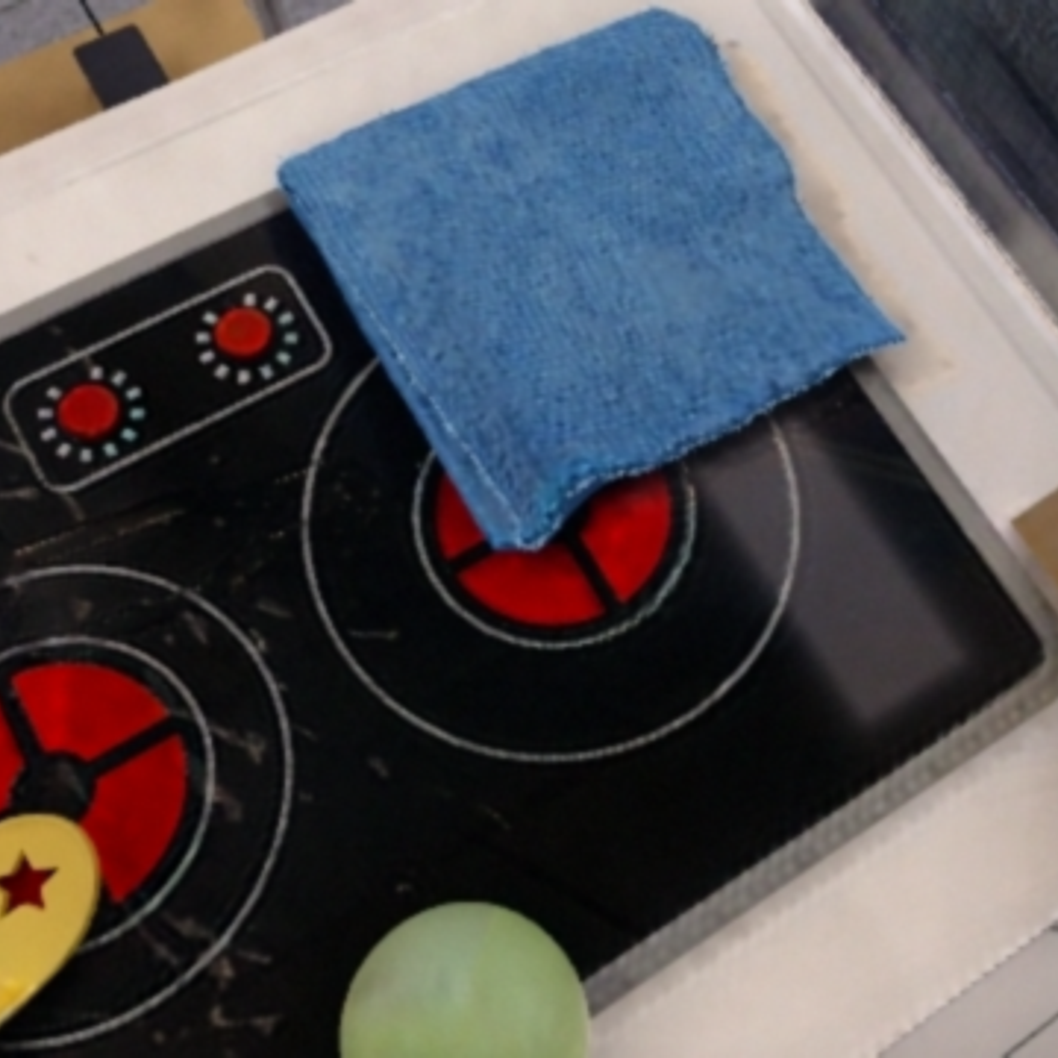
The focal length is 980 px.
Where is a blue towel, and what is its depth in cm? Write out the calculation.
Position in the image: (553, 251)
Edges: (385, 366), (782, 141)
Size in pixels = √((782 - 385)² + (366 - 141)²) = 456 px
True size ≈ 10.9 cm
Depth = focal length × true size / size in pixels = 980 × 10.9 / 456 = 23.4 cm
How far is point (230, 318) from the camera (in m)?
0.22
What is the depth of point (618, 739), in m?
0.20
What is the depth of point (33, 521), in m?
0.21
